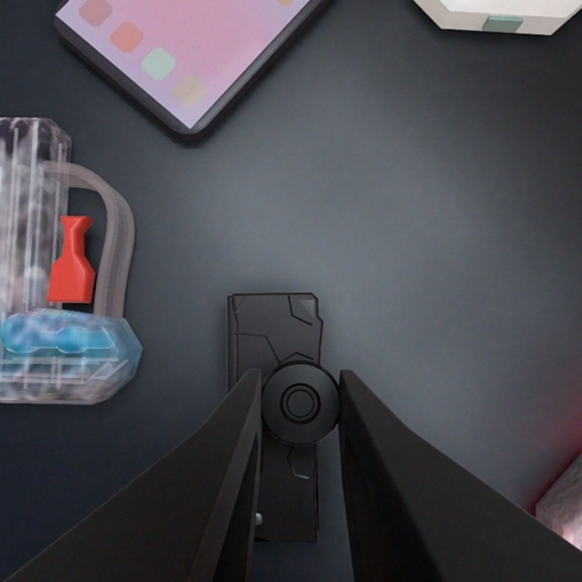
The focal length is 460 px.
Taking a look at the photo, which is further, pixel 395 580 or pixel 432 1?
pixel 432 1

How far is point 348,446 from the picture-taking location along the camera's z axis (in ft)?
0.328

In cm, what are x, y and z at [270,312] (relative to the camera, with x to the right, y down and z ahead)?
(-0.6, 0.6, 13.6)

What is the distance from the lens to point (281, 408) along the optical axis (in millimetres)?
110

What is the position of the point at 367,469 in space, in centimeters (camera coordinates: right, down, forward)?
(1.3, 3.0, 7.6)

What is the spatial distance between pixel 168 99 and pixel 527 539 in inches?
6.27

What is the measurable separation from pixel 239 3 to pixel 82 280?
111 mm

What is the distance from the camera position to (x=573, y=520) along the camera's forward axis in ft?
0.440

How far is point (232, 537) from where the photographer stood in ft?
0.291

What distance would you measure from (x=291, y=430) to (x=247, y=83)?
0.393 feet

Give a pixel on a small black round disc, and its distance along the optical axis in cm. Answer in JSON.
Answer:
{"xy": [304, 405], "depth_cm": 11.0}

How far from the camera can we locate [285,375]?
111mm

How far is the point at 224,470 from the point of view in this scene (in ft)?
0.206

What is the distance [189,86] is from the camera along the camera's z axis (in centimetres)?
15.9

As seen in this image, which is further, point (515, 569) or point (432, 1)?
point (432, 1)

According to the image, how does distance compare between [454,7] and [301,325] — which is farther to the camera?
[454,7]

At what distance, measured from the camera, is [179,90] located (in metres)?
0.159
